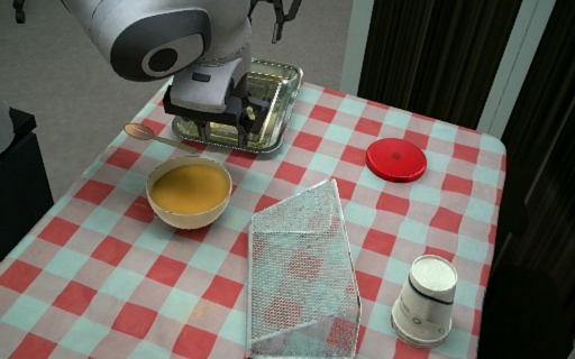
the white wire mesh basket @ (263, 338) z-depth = 27.1 inches.
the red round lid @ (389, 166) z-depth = 38.1 inches.
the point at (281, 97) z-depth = 43.4 inches.
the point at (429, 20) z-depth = 59.9 inches.
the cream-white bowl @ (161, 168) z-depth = 34.2 inches.
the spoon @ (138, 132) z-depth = 39.3 inches.
